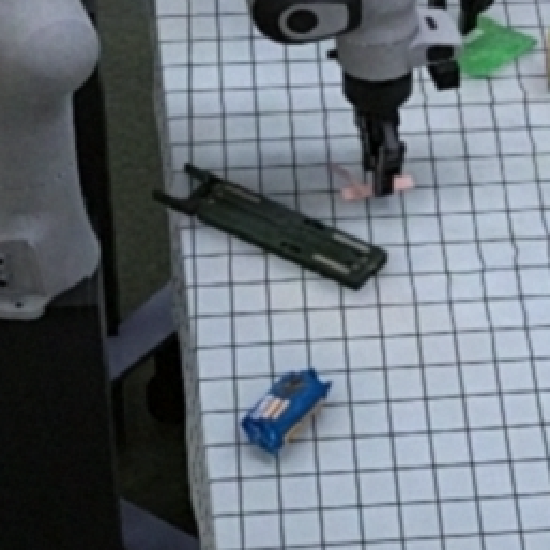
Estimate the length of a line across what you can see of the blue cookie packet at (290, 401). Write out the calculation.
True size ~ 9.7 cm
Endpoints: (255, 445), (314, 372)
Apparent size = sqrt((314 - 255)**2 + (445 - 372)**2) = 94 px
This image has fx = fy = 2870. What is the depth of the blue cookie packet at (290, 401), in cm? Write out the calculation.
Distance from the camera = focal length * true size / apparent size = 2870 * 9.7 / 94 = 296.2 cm
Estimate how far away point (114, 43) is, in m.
4.458
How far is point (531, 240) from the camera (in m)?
3.074
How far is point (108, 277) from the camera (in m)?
3.602
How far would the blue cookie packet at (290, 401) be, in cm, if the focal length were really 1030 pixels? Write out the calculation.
Distance from the camera = focal length * true size / apparent size = 1030 * 9.7 / 94 = 106.3 cm
